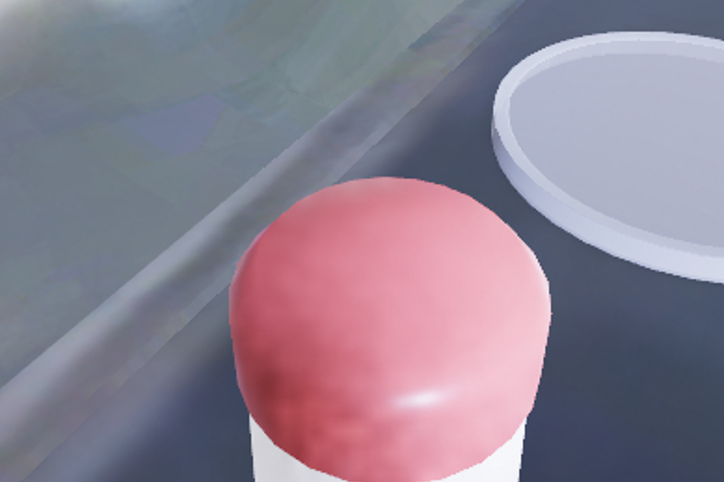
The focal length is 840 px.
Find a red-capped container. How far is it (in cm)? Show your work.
Pixel: (382, 280)
Edge pixels: (230, 332), (546, 332)
Apparent size = 546 - 230 = 316 px
Real size ~ 3.9 cm
Distance from the camera = focal length * real size / apparent size = 840 * 3.9 / 316 = 10.4 cm
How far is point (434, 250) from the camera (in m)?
0.107
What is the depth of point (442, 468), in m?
0.099
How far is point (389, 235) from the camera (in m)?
0.109
